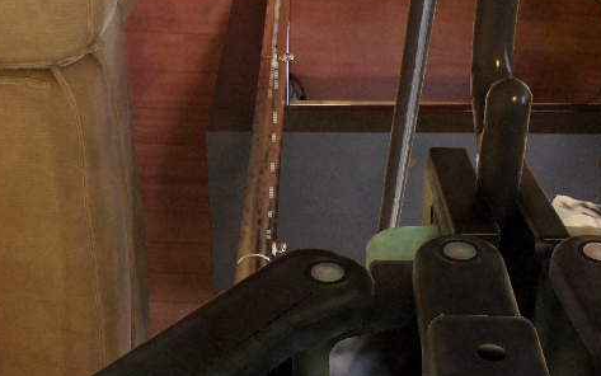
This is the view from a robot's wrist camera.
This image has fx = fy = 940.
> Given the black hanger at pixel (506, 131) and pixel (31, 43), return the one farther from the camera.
Pixel (31, 43).
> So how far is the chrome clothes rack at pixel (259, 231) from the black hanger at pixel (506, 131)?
Approx. 49.2 cm.
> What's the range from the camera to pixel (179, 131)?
Approx. 138.6 cm.
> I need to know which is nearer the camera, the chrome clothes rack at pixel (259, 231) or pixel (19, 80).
The chrome clothes rack at pixel (259, 231).
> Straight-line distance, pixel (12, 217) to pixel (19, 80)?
Approx. 13.7 cm.
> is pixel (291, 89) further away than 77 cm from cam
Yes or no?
Yes.
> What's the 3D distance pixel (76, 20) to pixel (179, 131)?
Approx. 54.4 cm.
